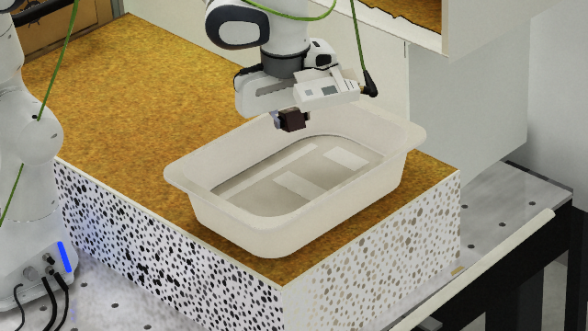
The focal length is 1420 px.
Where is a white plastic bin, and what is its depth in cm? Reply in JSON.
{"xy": [247, 188], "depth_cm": 257.8}
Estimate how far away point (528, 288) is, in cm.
298.6
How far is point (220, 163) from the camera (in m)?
2.593
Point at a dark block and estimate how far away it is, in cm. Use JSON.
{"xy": [297, 120], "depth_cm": 256.0}
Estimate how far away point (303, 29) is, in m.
2.443
